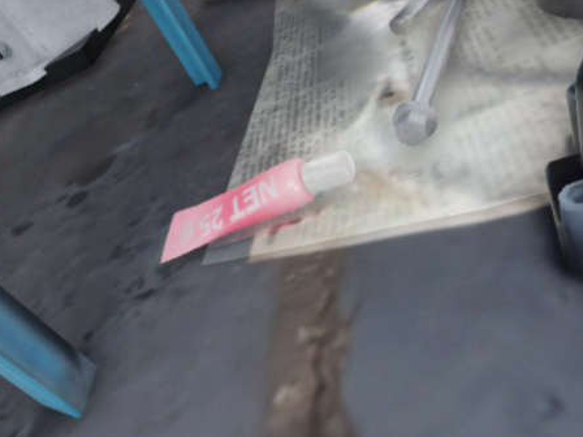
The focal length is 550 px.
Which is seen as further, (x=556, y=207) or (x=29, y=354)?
(x=29, y=354)

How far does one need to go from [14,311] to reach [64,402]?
0.04m

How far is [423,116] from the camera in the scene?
0.696 ft

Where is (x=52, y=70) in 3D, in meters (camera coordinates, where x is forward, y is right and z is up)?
(0.536, -0.234, 0.145)

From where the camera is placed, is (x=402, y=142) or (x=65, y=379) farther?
(x=402, y=142)

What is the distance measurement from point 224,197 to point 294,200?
0.04m

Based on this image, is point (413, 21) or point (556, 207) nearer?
point (556, 207)

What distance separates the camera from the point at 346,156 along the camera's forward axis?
209 mm

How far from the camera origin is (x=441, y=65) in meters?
0.24

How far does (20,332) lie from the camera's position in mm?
180

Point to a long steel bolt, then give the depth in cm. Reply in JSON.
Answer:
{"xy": [413, 121], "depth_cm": 20.9}

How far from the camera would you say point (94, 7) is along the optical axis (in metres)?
0.56

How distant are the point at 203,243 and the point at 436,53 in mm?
130

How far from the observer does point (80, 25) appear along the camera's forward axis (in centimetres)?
54.8

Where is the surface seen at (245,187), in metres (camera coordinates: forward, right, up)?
(0.228, -0.019, 0.013)

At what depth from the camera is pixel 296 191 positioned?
8.40 inches

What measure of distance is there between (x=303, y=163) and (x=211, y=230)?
48 mm

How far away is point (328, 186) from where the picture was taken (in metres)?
0.21
